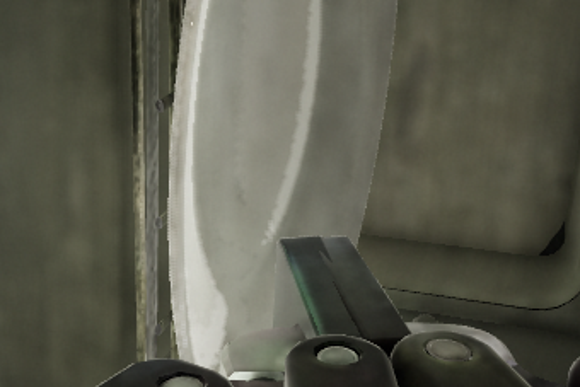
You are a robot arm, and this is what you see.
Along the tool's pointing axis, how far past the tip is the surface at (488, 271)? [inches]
8.7

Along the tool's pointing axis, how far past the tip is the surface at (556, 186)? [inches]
8.7

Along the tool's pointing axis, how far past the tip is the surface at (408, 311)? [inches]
8.6

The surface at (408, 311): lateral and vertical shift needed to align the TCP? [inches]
right 3.5 and down 4.1

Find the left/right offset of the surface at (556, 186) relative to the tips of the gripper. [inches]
right 5.4

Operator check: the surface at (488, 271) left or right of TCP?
right

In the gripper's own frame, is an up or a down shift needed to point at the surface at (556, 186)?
down

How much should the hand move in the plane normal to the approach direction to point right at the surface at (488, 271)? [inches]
right 4.6 and down 3.5

